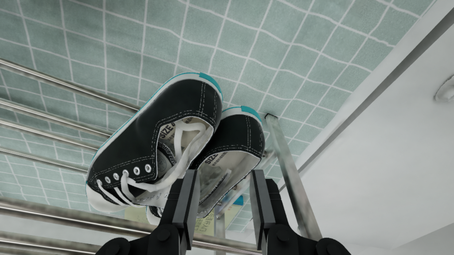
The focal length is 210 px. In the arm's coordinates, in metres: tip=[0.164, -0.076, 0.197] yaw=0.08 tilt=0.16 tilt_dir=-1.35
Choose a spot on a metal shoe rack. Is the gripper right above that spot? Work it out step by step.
Metal shoe rack: at (62, 213)
Spot straight below the gripper: (222, 51)
Offset right in the image ≈ -0.117 m
Offset up in the image ≈ -0.038 m
Image right, in the arm's axes = (cos(yaw), sin(yaw)) = (cos(0.08), sin(0.08)) = (0.997, 0.080)
Image up, in the arm's axes = (-sin(yaw), cos(yaw)) = (-0.080, 0.997)
Move = offset right × image right + offset up × image up = -0.117 × (0.997, 0.080) + (-0.038) × (-0.080, 0.997) = (-0.114, -0.047) m
Target = tip + move = (0.164, -0.076) + (-0.114, -0.047) = (0.050, -0.123) m
Length of the move = √((-0.114)² + (-0.047)²) = 0.123 m
Lined up (within 0.02 m)? 0.123 ≥ 0.02, so no
